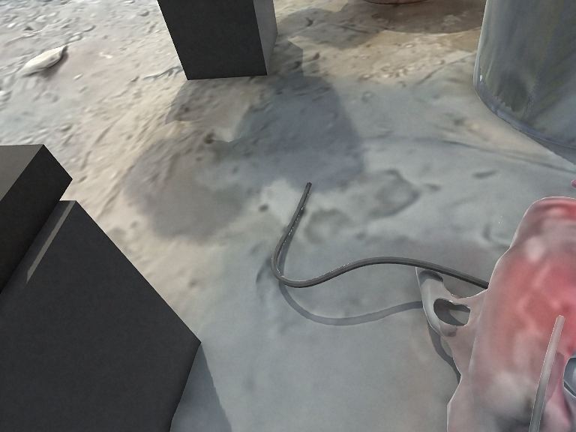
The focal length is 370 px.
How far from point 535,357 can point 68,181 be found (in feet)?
0.921

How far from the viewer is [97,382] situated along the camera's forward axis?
207 millimetres

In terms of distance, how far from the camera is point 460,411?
9.35 inches

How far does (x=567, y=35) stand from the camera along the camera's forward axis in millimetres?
332

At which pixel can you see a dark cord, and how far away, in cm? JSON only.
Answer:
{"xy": [441, 268], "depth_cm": 29.5}

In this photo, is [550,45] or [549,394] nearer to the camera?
[549,394]

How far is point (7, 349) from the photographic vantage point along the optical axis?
0.502ft

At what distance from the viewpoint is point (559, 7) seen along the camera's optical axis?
1.065ft

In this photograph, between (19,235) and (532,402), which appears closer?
(19,235)

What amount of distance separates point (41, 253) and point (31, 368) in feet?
0.166

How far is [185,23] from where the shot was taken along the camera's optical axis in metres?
0.559

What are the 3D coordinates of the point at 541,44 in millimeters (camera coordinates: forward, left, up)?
(354, -241, 163)

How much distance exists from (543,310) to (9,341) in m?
0.286

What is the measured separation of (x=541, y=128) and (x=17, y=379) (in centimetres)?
48.5

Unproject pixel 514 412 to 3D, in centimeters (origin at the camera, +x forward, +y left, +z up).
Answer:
(19.8, -12.0, -10.4)

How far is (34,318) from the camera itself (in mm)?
166

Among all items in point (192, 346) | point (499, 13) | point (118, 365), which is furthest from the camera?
point (499, 13)

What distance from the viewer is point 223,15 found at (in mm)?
544
